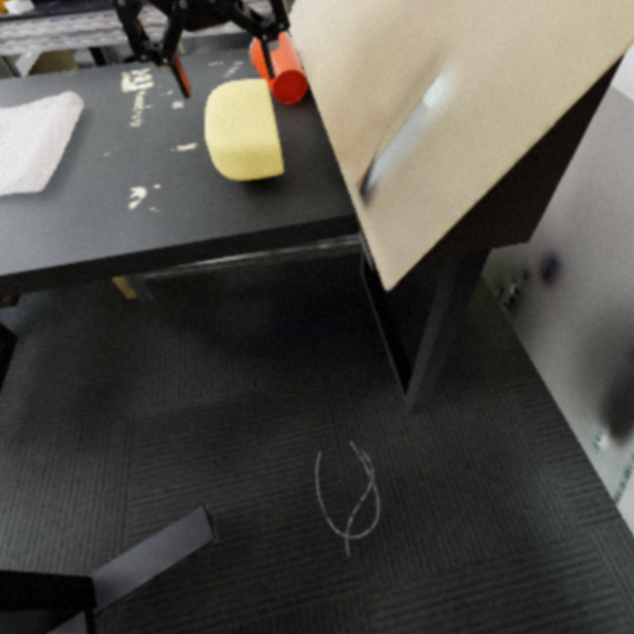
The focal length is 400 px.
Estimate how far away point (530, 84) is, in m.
0.26
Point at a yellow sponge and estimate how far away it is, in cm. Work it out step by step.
Position in the image: (249, 153)
Edge pixels: (206, 138), (275, 124)
Size in pixels = sqrt((275 - 206)**2 + (138 - 124)**2) = 70 px
Actual size ~ 7.5 cm
Depth = focal length * actual size / size in pixels = 400 * 7.5 / 70 = 42.9 cm
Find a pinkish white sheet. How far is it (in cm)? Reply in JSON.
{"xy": [15, 150], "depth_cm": 52.7}
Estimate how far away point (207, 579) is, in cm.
84.8
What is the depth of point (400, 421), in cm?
103.9
